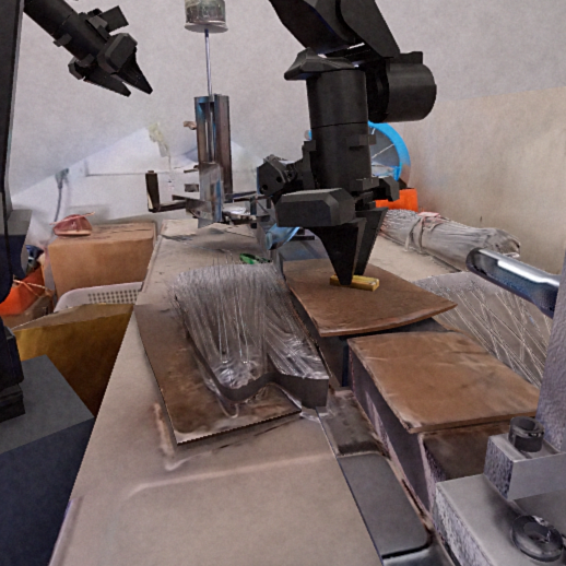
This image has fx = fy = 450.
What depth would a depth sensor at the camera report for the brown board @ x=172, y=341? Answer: From the viewpoint of this photo, the brown board @ x=172, y=341 is 465 millimetres away.
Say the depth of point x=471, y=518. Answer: Point x=471, y=518 sits 161 millimetres from the camera.
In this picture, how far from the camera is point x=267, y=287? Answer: In this image, the depth of point x=267, y=287 is roughly 545 millimetres.
